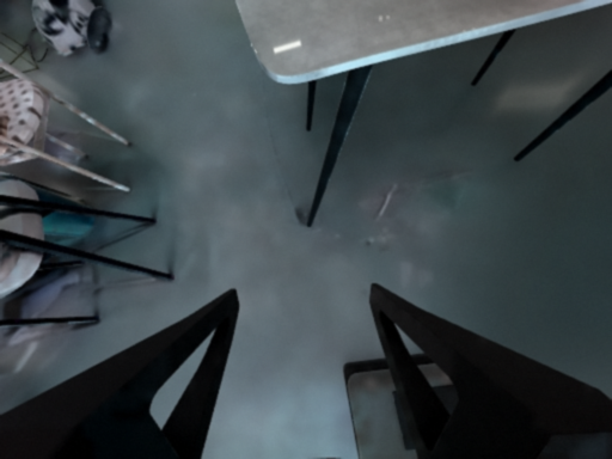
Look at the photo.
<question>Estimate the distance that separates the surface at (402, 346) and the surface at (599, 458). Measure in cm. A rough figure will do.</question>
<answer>6 centimetres or so.</answer>
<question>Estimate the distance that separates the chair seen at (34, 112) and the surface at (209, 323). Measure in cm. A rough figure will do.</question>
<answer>141 centimetres or so.</answer>
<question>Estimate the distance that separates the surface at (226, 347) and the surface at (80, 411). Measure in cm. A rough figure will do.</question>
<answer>6 centimetres or so.</answer>
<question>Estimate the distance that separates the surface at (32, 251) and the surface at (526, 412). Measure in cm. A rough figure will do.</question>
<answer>100 centimetres or so.</answer>
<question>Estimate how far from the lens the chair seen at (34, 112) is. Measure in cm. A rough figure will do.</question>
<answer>Maybe 80 centimetres.</answer>
